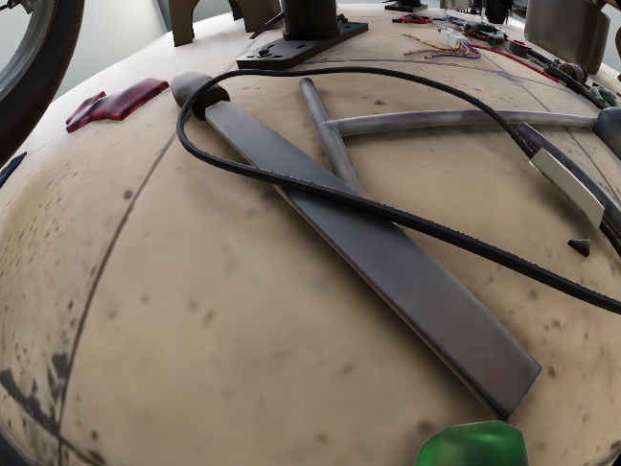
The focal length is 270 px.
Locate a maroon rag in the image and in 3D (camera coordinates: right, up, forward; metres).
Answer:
[135,98], at (-0.188, 0.145, 0.217)

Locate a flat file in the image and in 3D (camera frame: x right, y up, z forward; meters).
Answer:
[482, 368], at (0.043, -0.034, 0.051)

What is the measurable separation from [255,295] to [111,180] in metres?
0.14

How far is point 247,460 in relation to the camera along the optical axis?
0.177 feet

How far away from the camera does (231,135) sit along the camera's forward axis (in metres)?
0.12

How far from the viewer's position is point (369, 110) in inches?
5.73

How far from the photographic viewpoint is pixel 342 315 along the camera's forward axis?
0.256ft

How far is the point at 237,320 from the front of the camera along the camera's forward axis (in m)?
0.08

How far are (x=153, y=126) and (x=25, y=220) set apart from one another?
0.527 ft

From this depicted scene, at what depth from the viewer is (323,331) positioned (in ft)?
0.25

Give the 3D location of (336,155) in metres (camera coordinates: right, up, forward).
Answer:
(0.011, 0.032, 0.108)

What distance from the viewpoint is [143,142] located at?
16.5 cm

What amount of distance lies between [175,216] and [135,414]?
8.6 cm

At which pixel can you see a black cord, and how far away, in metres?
(576, 291), 0.048 metres

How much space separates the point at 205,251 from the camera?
9.8 cm

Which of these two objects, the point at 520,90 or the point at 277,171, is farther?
the point at 520,90

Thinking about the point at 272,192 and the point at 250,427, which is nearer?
the point at 250,427

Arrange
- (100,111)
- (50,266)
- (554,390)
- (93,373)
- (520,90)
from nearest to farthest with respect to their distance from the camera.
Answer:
1. (554,390)
2. (93,373)
3. (50,266)
4. (520,90)
5. (100,111)

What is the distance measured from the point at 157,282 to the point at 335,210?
0.243 feet

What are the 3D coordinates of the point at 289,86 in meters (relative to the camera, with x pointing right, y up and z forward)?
(-0.015, 0.110, 0.180)
